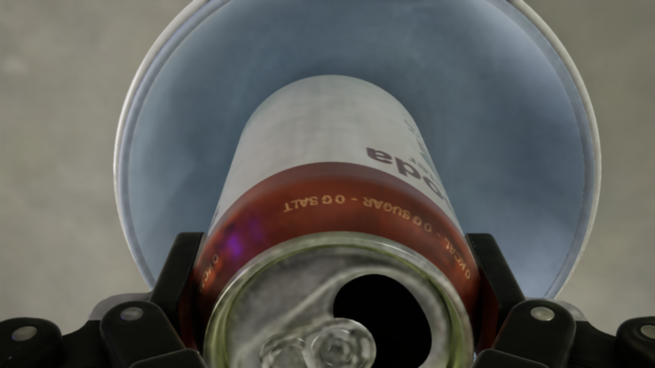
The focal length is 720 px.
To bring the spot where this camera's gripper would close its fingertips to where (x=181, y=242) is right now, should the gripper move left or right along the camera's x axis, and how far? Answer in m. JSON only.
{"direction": "left", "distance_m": 0.037}

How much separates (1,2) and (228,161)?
11.3 centimetres

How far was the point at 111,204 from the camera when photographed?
32.3cm

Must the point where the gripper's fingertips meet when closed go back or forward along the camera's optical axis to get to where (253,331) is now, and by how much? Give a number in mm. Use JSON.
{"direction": "back", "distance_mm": 41}

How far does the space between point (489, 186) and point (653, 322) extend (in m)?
0.150

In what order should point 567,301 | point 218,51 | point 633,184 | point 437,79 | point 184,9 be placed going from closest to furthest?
point 184,9, point 218,51, point 437,79, point 633,184, point 567,301

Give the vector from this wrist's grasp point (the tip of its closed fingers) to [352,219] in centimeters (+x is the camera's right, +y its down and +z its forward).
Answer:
(0.3, -1.1, -4.6)

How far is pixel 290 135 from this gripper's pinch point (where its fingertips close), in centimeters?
3.3

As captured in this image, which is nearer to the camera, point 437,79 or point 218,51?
point 218,51

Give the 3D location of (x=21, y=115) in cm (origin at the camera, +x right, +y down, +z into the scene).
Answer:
(-13.1, -2.9, 30.9)

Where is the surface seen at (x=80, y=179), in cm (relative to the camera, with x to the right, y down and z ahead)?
(-11.0, -0.2, 31.9)

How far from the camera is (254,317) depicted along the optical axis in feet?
0.475

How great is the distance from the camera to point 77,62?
0.984 feet

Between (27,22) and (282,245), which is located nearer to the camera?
(282,245)

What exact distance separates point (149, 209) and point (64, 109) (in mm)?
91

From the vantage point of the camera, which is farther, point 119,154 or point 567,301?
point 567,301

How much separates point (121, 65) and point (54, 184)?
0.065 m

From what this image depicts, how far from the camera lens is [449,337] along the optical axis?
5.80 inches

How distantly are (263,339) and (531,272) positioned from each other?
13.4 cm

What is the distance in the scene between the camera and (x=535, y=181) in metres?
0.258

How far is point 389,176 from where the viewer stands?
0.155 m

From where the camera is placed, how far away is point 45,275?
0.337m

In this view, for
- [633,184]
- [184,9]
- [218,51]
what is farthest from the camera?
[633,184]

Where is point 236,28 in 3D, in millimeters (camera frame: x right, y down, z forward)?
(-31, -53, 246)

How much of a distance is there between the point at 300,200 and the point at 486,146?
152 mm

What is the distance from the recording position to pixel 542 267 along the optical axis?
247 mm

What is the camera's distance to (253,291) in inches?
5.62
